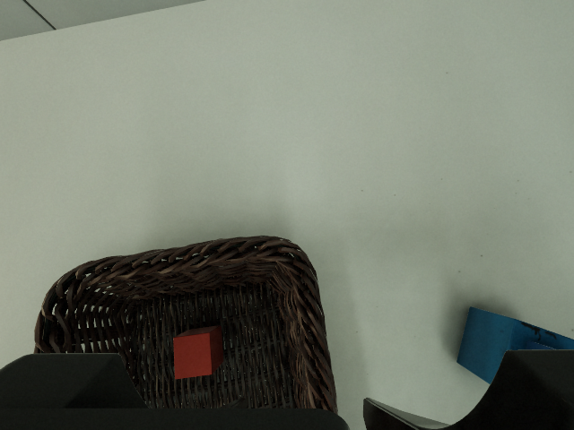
Prompt: How far from the camera would you say the small red block at column 188, row 354 is? [millimeters] Leave out the unit.
Response: 194

Prompt: Does the dark brown woven basket at column 233, row 274 lie beyond 400 mm of the camera?
Response: no

Prompt: Quick one: depth of the spot at pixel column 310, row 37? [millimeters] Leave out the unit.
Response: 286

Prompt: From the camera, how far is the spot at pixel column 464, row 210? [millimeters] Leave out the unit.
Response: 245

Prompt: For my depth test, please say which of the spot at pixel column 258, row 238 and the spot at pixel column 161, row 205 is the farther object.
Response: spot at pixel column 161, row 205

Prompt: How long would a straight line from the dark brown woven basket at column 233, row 274 to the small red block at column 188, row 354 be? [millimeters] Leave out the unit.
Response: 66

Prompt: Please report the distance between the lens and the spot at pixel column 250, row 21. [millimeters] Leave out the unit.
Response: 293

